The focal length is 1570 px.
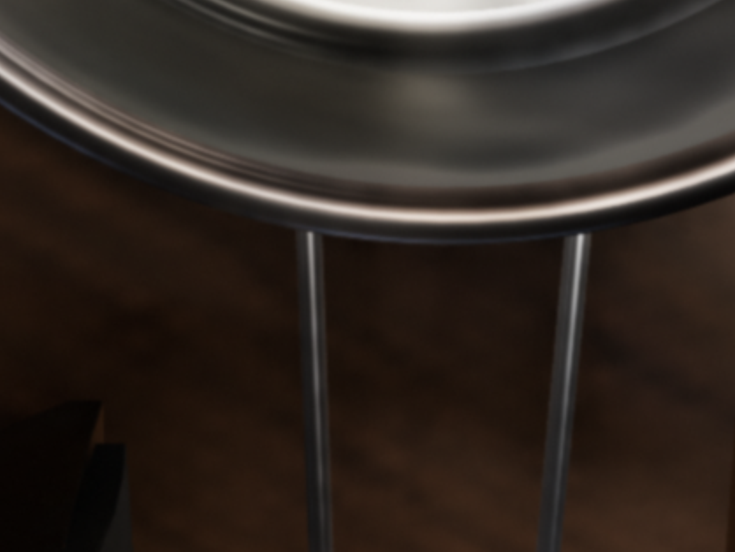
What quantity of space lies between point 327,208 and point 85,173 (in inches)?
1.48

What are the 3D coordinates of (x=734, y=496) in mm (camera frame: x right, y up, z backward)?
(27, -16, -117)

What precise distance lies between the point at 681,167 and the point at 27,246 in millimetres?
62

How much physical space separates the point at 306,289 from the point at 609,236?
0.127 ft

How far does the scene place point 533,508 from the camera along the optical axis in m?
0.148

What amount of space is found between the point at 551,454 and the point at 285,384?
3.6cm

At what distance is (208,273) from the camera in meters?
0.141

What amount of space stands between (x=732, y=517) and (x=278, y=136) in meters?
0.044

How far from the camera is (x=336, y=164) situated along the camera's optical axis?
11.1 centimetres

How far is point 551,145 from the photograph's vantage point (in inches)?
4.49

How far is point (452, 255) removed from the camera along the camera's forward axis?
140 mm

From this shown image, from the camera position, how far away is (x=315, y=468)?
11.5 centimetres

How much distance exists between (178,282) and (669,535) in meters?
0.052

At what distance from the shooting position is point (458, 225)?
0.108 meters

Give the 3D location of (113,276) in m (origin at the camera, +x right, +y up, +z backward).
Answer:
(-0.023, 0.000, -0.141)

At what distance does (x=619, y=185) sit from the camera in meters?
0.107

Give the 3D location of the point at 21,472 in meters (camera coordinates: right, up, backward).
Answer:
(-0.024, -0.014, -0.110)

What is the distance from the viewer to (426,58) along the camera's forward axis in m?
0.131
